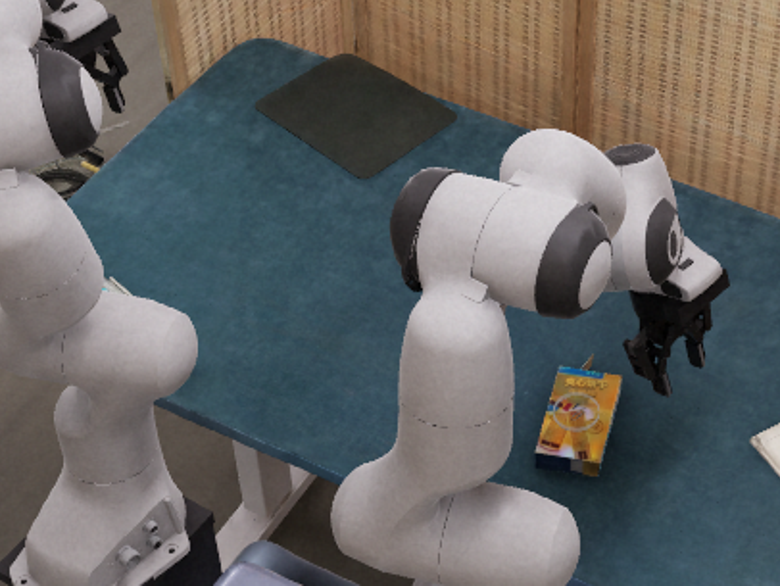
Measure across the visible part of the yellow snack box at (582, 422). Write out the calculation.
Real size ~ 8.9 cm
Edges: (545, 413), (610, 430)
Size in pixels = sqrt((610 - 545)**2 + (430 - 413)**2) = 67 px
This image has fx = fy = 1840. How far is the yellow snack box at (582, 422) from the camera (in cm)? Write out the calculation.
Distance from the camera = focal length * real size / size in pixels = 1840 * 8.9 / 67 = 244.4 cm
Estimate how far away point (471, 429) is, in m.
1.722
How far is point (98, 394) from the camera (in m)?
2.032
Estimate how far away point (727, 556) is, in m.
2.269
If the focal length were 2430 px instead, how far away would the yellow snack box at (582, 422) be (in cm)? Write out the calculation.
Distance from the camera = focal length * real size / size in pixels = 2430 * 8.9 / 67 = 322.8 cm
